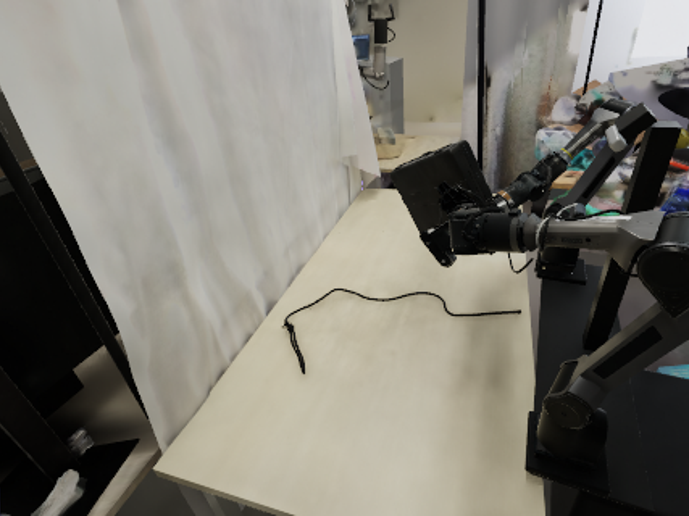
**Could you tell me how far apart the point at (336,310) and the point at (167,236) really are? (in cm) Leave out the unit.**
52.0

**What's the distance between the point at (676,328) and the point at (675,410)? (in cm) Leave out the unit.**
77.3

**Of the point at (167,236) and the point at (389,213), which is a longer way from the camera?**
point at (389,213)

